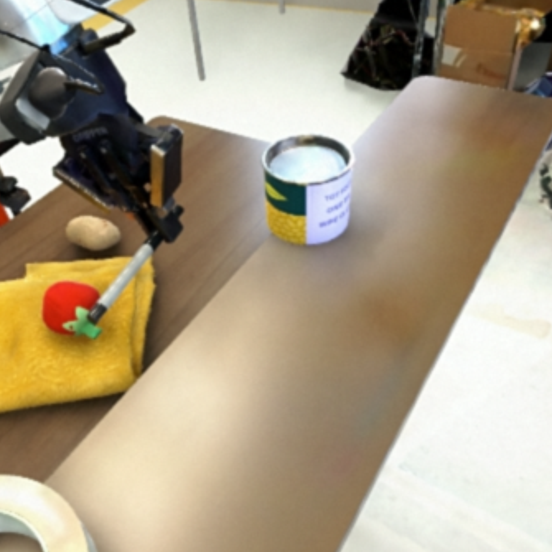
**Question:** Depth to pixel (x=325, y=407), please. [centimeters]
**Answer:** 32.2 centimetres

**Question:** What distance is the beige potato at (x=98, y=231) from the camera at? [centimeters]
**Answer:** 61.0 centimetres

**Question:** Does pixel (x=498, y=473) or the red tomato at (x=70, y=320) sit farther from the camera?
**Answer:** pixel (x=498, y=473)

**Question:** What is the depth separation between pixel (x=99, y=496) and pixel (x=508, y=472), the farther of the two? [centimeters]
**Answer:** 87.3 centimetres

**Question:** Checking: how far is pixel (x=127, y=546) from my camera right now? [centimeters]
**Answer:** 26.8 centimetres

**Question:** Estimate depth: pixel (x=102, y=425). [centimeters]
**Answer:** 31.7 centimetres

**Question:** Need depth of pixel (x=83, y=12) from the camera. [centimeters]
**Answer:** 36.5 centimetres

